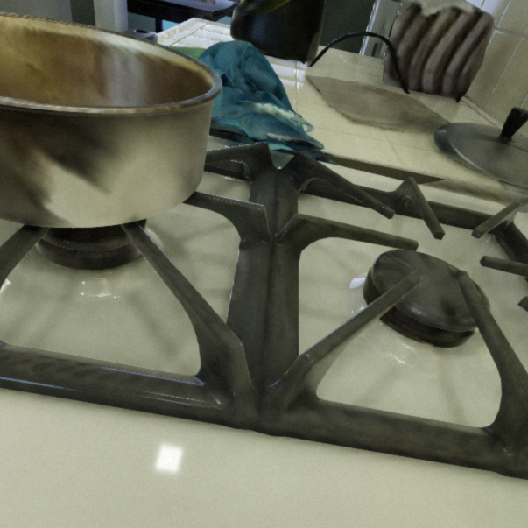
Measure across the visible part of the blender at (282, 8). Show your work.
Physical size ≈ 15.3 cm
Opposite edges: (243, 0), (322, 18)
Apparent size = sqrt((322 - 243)^2 + (18 - 0)^2) = 81 px
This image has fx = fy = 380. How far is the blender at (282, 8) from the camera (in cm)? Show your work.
Distance from the camera = focal length * physical size / apparent size = 380 * 15.3 / 81 = 71.8 cm
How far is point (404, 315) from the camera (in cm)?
23.5
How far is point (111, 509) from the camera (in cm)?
12.0
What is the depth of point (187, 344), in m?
0.213
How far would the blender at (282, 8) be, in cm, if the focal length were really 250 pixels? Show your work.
Distance from the camera = focal length * physical size / apparent size = 250 * 15.3 / 81 = 47.2 cm
